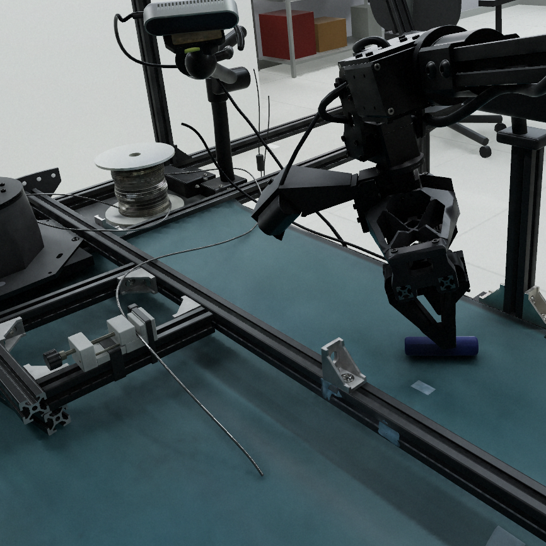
> quick q: the point at (x=7, y=541) under 30 centimeters from the cam? Answer yes or no.
No.
> quick q: the clamp at (x=116, y=346) under 30 centimeters from the cam? Answer yes or no.
No.
> quick q: the metal bracket at (x=347, y=379) under 79 centimeters from the cam? Answer yes or no.
Yes.
> quick q: the point at (x=480, y=470) under 30 centimeters from the cam? Answer yes or no.
No.
> quick q: the point at (x=545, y=66) under 18 centimeters from the cam? Answer yes or no.
No.
